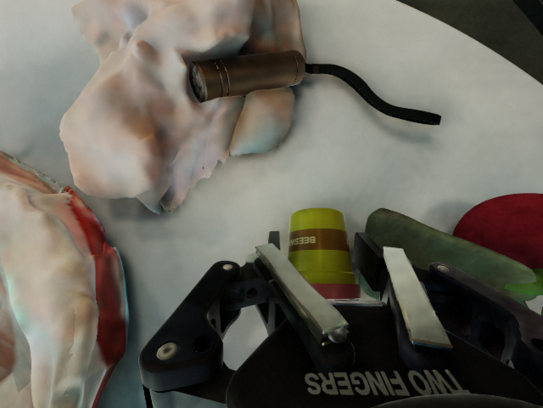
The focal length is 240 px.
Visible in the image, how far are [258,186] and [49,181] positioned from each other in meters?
0.166

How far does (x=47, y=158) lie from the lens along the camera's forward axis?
7.71 inches

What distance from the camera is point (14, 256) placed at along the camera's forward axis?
0.134 m

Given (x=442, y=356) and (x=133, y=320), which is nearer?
(x=442, y=356)

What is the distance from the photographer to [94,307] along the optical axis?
12.9 cm

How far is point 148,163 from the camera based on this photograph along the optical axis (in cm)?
14.3

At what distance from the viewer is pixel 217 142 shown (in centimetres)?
18.9

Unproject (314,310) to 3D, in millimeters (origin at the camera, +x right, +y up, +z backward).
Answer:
(13, -33, -75)

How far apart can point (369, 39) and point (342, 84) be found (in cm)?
5.6

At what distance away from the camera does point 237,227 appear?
189mm

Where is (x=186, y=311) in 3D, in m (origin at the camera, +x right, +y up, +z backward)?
(-0.030, -0.038, -0.086)

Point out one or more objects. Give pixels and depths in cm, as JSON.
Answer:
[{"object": "metal cylinder", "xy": [250, 79], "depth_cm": 16.9}]

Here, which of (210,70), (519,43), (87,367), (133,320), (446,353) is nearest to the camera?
(446,353)

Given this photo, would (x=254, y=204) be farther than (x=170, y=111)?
Yes

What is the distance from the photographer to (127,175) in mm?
148

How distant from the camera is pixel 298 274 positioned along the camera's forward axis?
95mm

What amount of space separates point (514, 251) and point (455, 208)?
0.205ft
